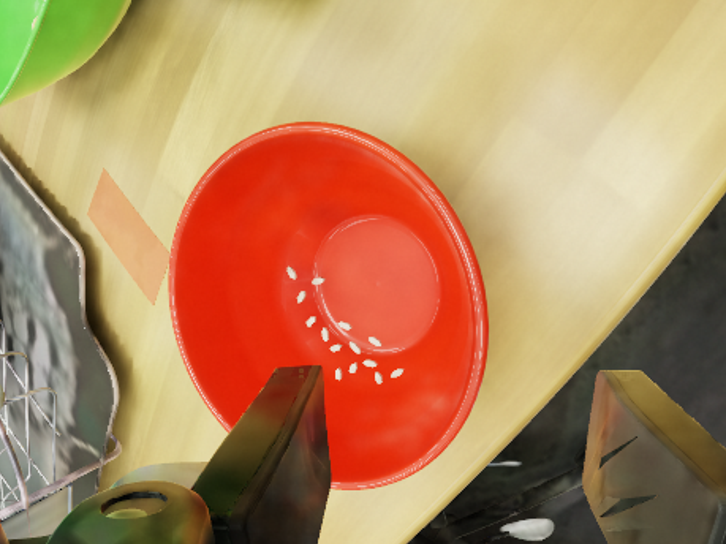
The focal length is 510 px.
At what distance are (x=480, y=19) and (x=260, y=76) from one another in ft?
0.304

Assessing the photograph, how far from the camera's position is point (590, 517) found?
35.53 inches

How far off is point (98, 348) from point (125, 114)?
129mm

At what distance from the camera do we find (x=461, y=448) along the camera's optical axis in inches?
7.30

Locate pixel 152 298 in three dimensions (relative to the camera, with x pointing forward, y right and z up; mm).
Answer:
(255, -112, -11)

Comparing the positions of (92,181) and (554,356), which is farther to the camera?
(92,181)

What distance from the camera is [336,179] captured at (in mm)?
166

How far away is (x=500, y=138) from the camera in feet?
0.527

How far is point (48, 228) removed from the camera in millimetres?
287

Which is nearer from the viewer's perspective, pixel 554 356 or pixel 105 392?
pixel 554 356

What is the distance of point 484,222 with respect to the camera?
16.8cm

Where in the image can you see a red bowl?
(381, 326)

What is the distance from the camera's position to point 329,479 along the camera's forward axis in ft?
0.252

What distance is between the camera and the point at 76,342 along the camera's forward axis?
0.283 m

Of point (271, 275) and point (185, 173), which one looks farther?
point (185, 173)

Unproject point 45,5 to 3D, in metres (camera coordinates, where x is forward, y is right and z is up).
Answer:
(0.163, -0.131, 0.112)

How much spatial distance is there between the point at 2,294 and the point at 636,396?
16.40 inches

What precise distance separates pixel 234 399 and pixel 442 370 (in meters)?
0.073
